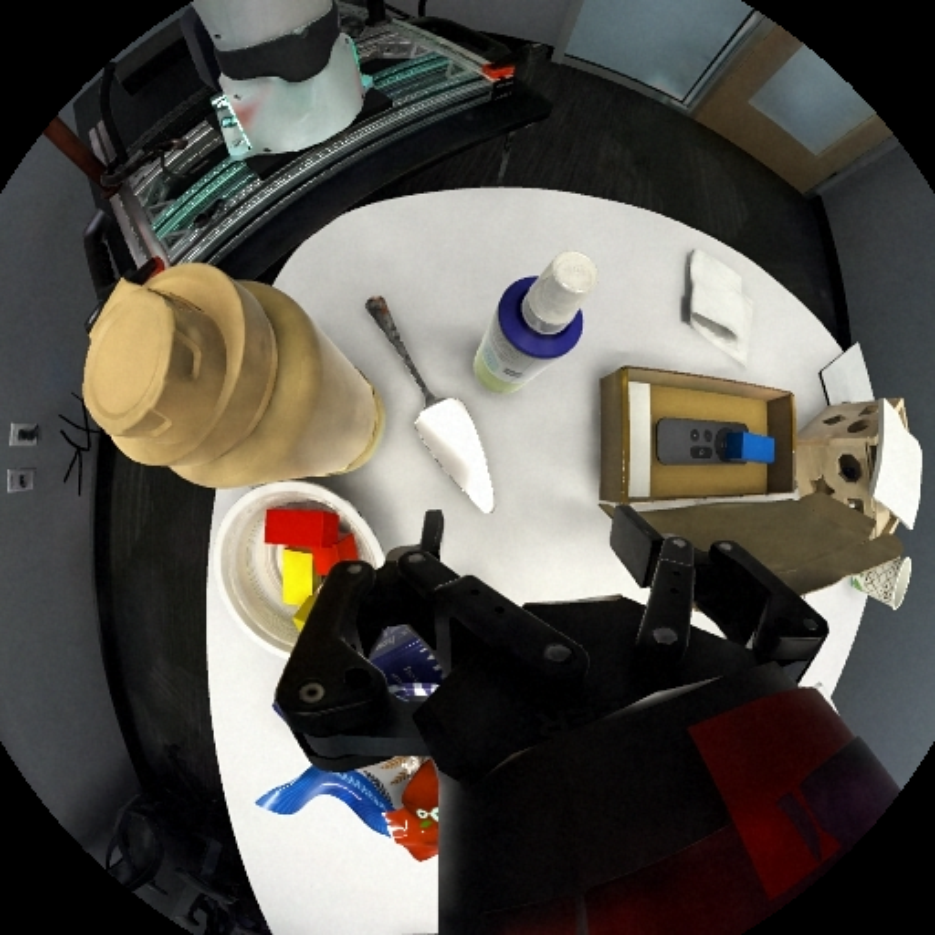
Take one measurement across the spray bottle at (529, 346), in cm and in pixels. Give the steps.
Actual span: about 4.3 cm
Endpoints: (493, 318), (551, 363)
Span in pixels = sqrt((551 - 493)^2 + (363 - 318)^2) = 73 px
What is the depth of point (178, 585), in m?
1.032
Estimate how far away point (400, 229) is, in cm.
32.1
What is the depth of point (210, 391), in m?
0.084
